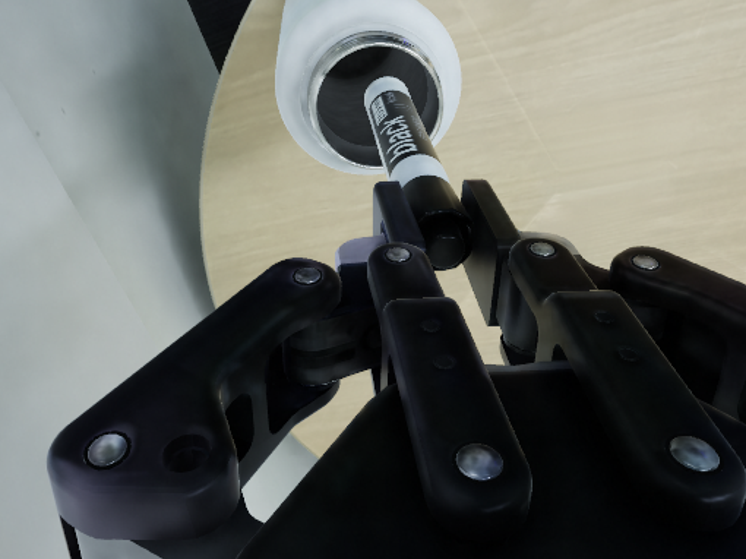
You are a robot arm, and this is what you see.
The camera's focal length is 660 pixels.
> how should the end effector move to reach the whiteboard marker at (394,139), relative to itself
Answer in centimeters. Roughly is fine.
left by 1, up by 1, forward by 4
